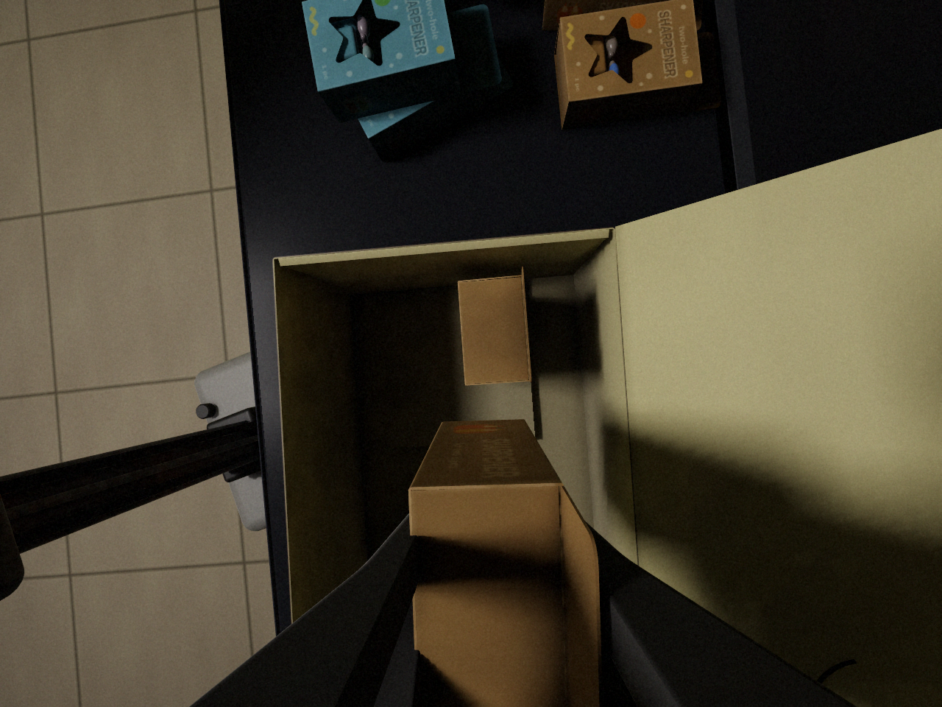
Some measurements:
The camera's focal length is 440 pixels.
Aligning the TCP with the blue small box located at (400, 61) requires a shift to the left.
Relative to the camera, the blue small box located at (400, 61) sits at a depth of 0.231 m.
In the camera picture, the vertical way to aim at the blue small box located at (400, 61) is up.
